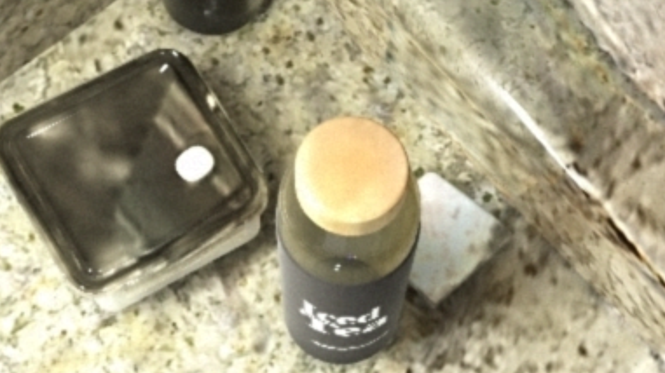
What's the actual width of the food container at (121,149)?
4.9 in, roughly.
